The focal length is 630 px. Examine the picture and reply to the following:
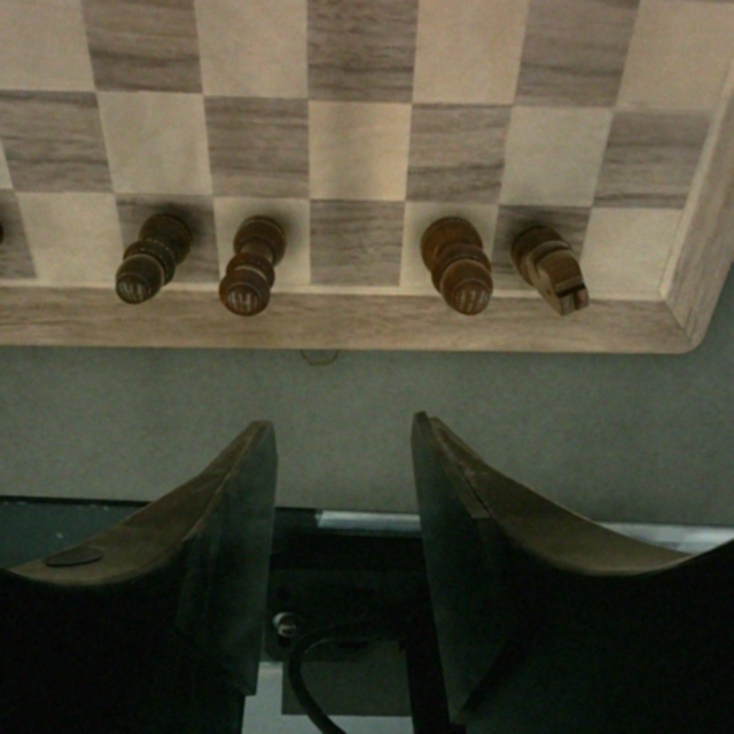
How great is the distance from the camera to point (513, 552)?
0.077 meters

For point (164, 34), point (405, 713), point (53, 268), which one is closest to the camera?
point (164, 34)

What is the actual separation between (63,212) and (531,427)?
20.7cm

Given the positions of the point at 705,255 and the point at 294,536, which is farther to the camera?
the point at 294,536

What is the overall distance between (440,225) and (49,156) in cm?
12.2

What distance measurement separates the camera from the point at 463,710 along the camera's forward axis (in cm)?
10.6

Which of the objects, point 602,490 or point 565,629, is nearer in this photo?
point 565,629

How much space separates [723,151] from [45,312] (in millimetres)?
231

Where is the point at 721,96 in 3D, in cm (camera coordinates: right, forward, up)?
(10.7, 18.9, 8.1)

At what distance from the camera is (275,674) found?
0.382m

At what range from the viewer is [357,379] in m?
0.269

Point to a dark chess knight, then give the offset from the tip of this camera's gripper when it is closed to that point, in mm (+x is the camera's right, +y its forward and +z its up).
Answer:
(537,255), offset (57, 48, 44)

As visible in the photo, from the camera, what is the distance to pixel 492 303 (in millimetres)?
223

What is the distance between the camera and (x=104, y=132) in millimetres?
188

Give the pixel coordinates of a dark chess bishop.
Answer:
(133, 275)

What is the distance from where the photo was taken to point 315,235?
0.207 metres

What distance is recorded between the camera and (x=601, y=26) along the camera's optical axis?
177 mm

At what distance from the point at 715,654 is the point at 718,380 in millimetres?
274

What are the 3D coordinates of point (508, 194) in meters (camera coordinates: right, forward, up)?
(0.046, 0.202, 0.056)
